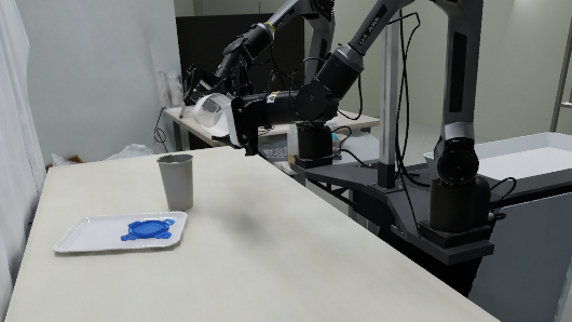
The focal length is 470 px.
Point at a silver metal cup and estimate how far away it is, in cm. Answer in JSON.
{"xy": [176, 198], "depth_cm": 112.2}
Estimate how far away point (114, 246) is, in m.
0.938
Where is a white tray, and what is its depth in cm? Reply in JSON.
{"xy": [106, 238], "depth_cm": 100.6}
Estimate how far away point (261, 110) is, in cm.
82.1
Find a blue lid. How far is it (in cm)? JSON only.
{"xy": [154, 225], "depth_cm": 104.8}
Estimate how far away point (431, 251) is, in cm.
81.3
